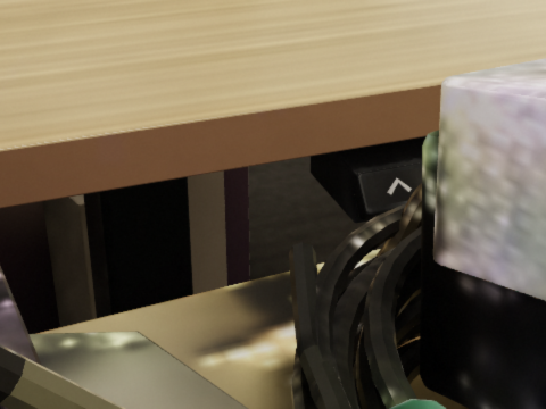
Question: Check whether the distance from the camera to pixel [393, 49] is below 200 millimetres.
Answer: no

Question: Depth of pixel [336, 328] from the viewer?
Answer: 208 millimetres

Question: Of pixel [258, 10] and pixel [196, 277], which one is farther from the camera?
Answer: pixel [196, 277]

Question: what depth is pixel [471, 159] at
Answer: 170 millimetres

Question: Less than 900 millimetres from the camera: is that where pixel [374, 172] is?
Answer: yes

